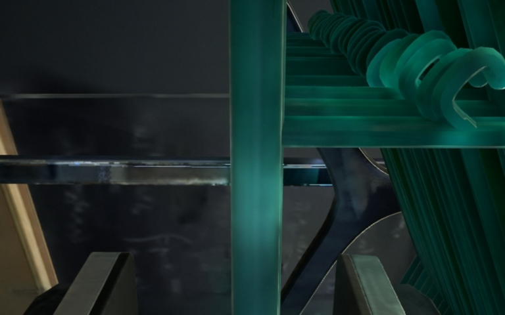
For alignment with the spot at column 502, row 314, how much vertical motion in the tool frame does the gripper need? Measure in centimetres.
Down 5.2 centimeters.
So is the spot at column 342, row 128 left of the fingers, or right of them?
Right.
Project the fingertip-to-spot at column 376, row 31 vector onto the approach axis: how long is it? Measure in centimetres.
Roughly 8.2 centimeters.
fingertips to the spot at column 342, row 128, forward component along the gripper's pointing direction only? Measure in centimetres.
Roughly 0.8 centimeters.
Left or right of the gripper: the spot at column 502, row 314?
Right.
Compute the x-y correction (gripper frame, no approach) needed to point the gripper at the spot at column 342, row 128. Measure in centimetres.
Right 1.9 centimeters, up 2.9 centimeters.
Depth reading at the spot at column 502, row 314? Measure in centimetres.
Roughly 17.8 centimeters.
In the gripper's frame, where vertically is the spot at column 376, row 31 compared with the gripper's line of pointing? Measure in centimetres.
Up 4.1 centimeters.
